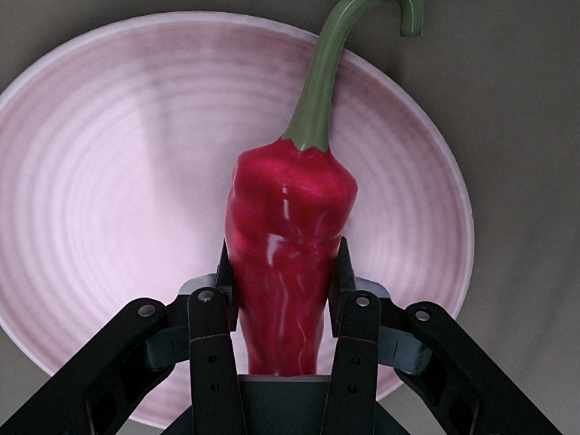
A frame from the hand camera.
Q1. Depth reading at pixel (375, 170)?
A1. 6.9 inches

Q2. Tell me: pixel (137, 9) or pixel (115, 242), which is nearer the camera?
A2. pixel (137, 9)

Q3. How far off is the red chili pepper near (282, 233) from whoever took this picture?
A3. 5.3 inches

